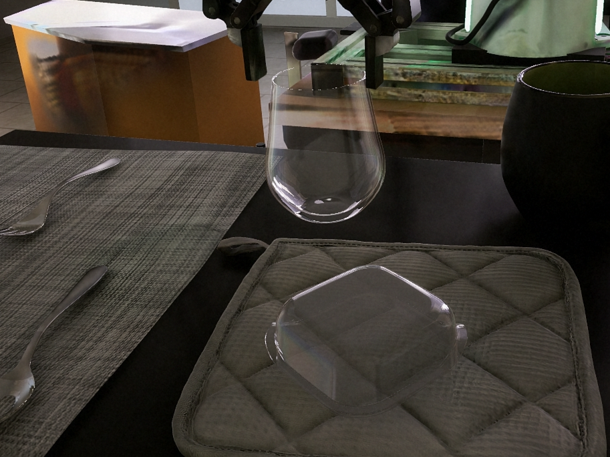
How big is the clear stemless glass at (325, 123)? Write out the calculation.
True size ≈ 12.2 cm
Endpoints: (325, 64), (325, 222)
Size in pixels = 222 - 64 = 158 px
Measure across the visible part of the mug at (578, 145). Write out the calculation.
True size ≈ 13.3 cm
Endpoints: (578, 60), (578, 237)
Size in pixels = 237 - 60 = 177 px
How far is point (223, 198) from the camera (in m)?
0.606
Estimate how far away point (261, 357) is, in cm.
40.1
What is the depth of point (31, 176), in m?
0.662
